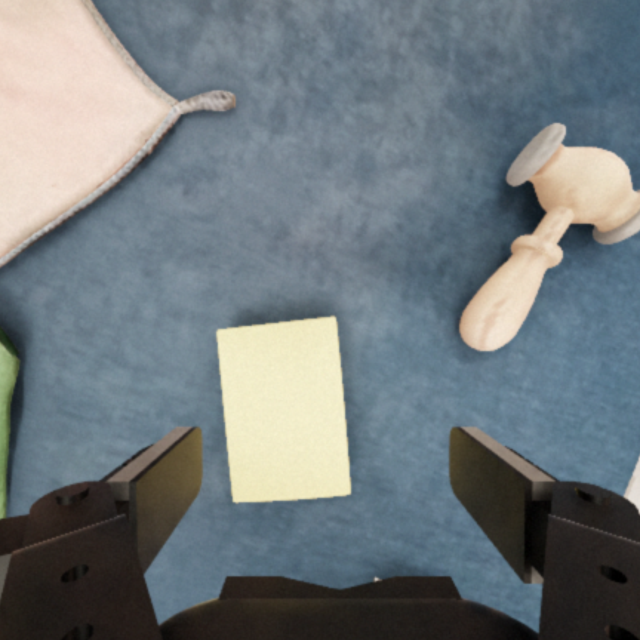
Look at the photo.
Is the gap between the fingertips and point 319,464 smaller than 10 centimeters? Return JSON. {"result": true}
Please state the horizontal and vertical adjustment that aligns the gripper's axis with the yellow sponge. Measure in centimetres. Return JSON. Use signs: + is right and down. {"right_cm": -0.9, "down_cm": -0.1}
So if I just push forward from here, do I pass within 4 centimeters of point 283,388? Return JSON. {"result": true}
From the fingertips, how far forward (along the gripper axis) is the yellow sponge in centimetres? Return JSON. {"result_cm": 6.4}
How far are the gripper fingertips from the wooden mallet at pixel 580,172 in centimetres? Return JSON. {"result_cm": 18.5}
